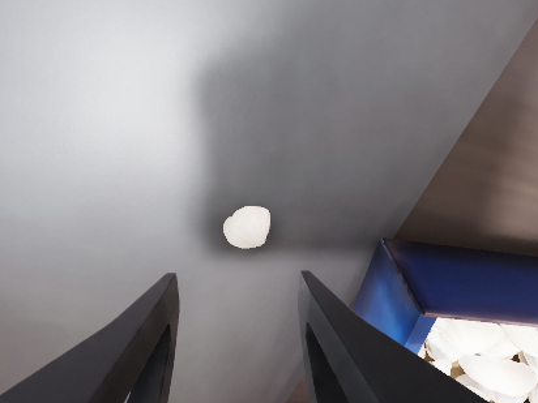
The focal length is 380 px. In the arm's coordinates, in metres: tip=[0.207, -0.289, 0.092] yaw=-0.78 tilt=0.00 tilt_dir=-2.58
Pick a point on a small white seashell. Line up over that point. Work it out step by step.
Small white seashell: pixel (253, 228)
Where the gripper would land: (239, 233)
Gap right in the image ≈ 0.005 m
Gap up in the image ≈ 0.002 m
Image right, in the arm's axes = (cos(yaw), sin(yaw)) = (cos(-0.78), sin(-0.78)) = (0.711, -0.703)
Image up, in the arm's axes = (-sin(yaw), cos(yaw)) = (0.703, 0.711)
Move = gap right · image right + gap up · image up = 0.005 · (0.711, -0.703) + 0.002 · (0.703, 0.711) = (0.005, -0.002) m
New position = tip + move = (0.207, -0.289) + (0.005, -0.002) = (0.212, -0.291) m
Distance to move = √(0.005² + (-0.002)²) = 0.005 m
Lined up before moving (within 0.02 m)? 0.005 < 0.02, so yes
